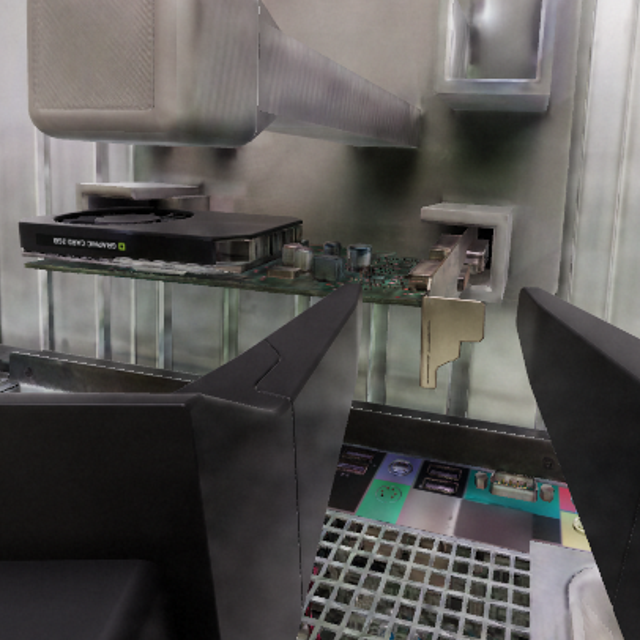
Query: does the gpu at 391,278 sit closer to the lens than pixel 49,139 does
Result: yep
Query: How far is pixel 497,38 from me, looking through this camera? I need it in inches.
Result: 6.2 in
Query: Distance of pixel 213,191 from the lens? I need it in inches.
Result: 9.3 in
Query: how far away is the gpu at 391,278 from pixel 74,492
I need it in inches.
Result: 4.8 in
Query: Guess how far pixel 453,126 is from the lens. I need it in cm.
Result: 17.5 cm
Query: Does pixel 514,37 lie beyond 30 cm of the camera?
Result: nope
